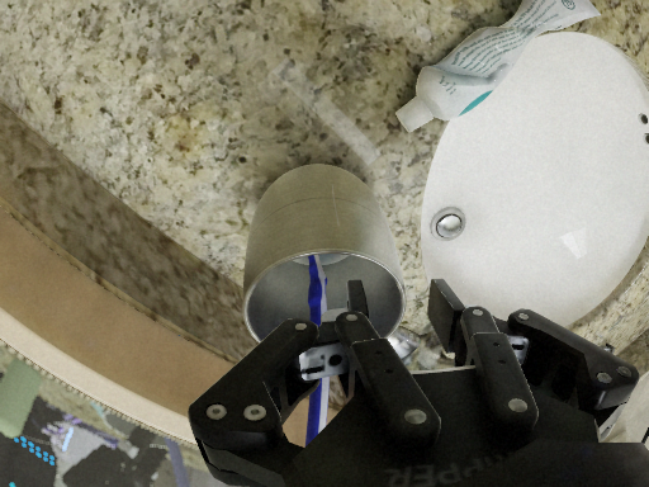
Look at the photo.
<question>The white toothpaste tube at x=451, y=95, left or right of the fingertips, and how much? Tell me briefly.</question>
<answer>38 millimeters right, roughly.</answer>
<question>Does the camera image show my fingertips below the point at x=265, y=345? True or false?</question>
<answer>False.</answer>
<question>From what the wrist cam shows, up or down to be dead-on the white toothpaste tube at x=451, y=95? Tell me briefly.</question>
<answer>Go up.</answer>
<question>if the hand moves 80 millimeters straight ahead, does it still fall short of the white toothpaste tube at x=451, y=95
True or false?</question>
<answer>False.</answer>
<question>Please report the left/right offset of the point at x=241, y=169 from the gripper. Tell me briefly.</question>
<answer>Should be 96 millimeters left.</answer>
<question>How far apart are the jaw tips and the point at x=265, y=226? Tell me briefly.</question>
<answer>The fingertips are 73 millimeters from the point at x=265, y=226.</answer>
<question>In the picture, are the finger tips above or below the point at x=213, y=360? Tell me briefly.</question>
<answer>In the picture, the finger tips are above the point at x=213, y=360.</answer>
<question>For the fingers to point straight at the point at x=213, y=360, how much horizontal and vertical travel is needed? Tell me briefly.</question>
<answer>Move 113 millimeters left and 66 millimeters down.</answer>
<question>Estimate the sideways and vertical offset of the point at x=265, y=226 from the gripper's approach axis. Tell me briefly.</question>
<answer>Go 65 millimeters left and 34 millimeters up.</answer>
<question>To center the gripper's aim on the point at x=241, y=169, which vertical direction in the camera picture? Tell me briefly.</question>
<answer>Head up to aim at the point at x=241, y=169.</answer>
